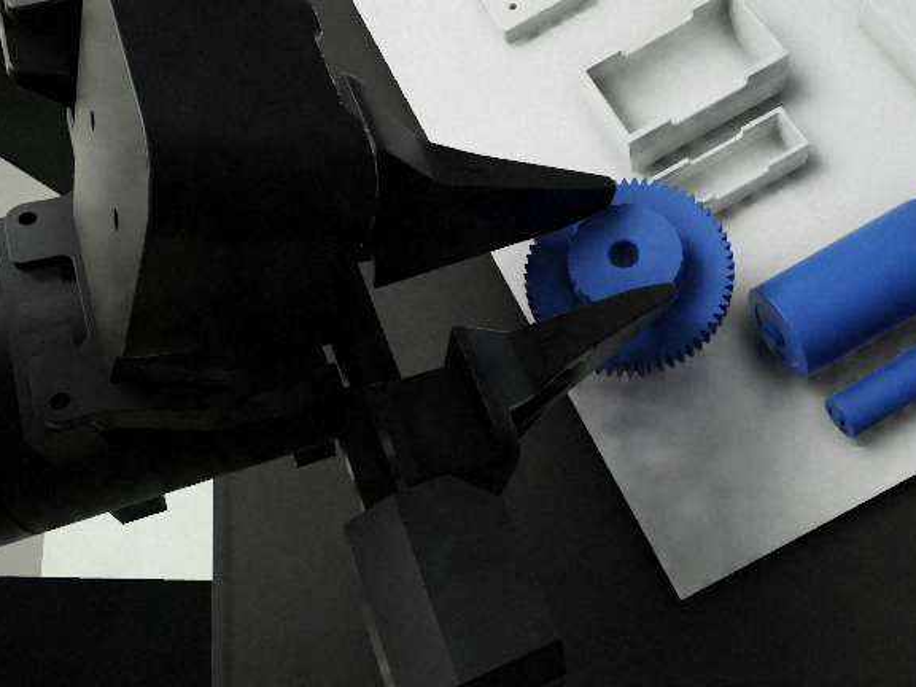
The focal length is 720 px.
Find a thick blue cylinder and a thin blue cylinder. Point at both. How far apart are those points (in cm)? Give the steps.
Thick blue cylinder: pixel (810, 337), depth ≈ 21.4 cm
Thin blue cylinder: pixel (913, 385), depth ≈ 22.0 cm
Offset in the image plane ≈ 3.7 cm
Depth offset = 22.0 − 21.4 = 0.6 cm
Distance = √(offset in the image plane² + depth offset²) = √(3.7² + 0.6²) = 3.7 cm
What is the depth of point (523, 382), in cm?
15.7
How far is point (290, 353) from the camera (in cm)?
13.6
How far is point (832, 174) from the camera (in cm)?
26.2
